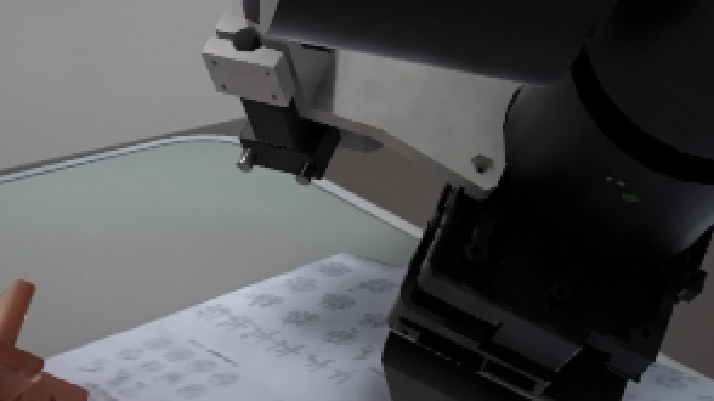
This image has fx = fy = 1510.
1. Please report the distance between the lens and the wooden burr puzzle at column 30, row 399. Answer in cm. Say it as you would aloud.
Sixty-two centimetres
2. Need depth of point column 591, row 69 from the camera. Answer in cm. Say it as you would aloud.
Thirty-four centimetres
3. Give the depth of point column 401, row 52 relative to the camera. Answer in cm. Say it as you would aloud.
Twenty-nine centimetres
